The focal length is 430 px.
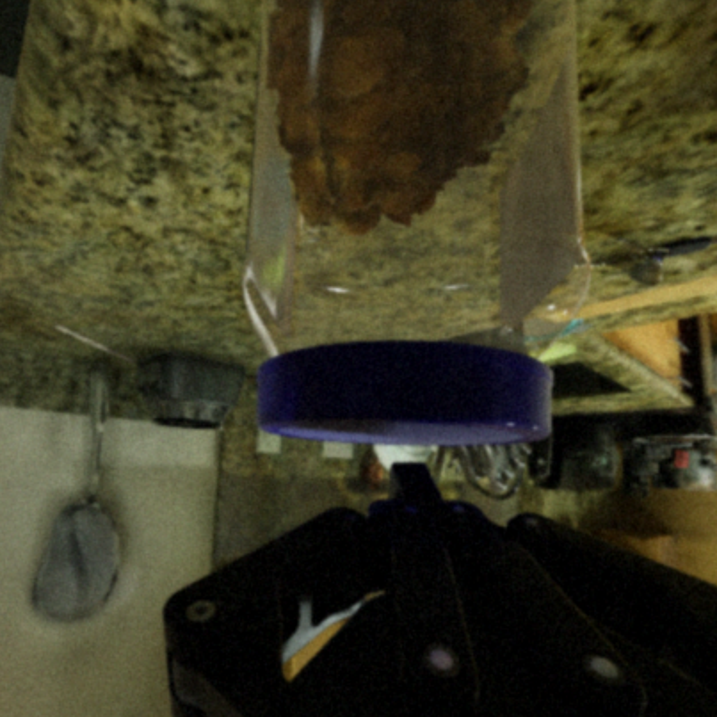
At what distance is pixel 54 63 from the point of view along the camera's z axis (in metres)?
0.219

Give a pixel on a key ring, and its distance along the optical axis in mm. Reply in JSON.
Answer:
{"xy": [641, 274], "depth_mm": 414}

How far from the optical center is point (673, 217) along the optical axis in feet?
1.129

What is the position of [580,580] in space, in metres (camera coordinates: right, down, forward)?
(0.058, 0.062, 0.112)

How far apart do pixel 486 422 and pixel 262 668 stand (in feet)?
0.283

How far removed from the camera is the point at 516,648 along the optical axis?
0.075 m

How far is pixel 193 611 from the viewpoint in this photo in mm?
73

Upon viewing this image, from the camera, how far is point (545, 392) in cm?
14.7

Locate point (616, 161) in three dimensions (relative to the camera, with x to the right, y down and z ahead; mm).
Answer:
(148, -107, 288)

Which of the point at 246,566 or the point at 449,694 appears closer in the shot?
the point at 449,694

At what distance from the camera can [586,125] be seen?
0.262 m

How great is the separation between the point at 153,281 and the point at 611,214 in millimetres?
410

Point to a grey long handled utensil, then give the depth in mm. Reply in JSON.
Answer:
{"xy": [61, 595], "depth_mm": 682}

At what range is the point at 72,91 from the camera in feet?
0.769

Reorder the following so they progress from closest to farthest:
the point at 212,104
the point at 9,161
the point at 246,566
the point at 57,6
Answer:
the point at 246,566 < the point at 57,6 < the point at 212,104 < the point at 9,161

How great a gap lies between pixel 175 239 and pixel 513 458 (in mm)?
627

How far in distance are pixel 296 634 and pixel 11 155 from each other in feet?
1.123

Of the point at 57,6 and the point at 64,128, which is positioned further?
the point at 64,128

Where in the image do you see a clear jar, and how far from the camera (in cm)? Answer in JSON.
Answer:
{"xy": [386, 27], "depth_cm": 15.1}

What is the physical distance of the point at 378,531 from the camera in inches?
4.65
